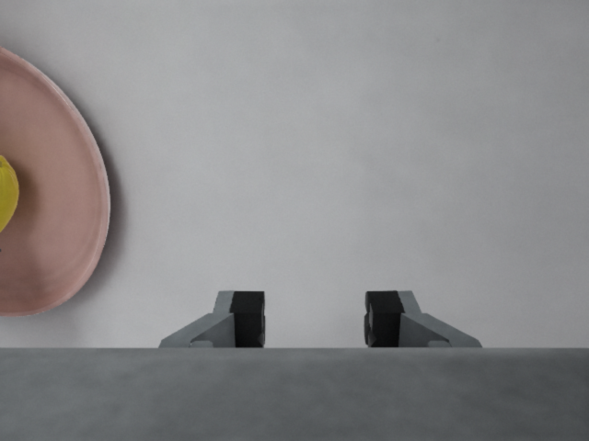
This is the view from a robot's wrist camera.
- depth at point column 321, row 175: 342 mm
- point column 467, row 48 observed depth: 301 mm
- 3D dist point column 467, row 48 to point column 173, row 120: 181 mm
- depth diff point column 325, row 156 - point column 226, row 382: 223 mm
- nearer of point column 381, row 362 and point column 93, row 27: point column 381, row 362
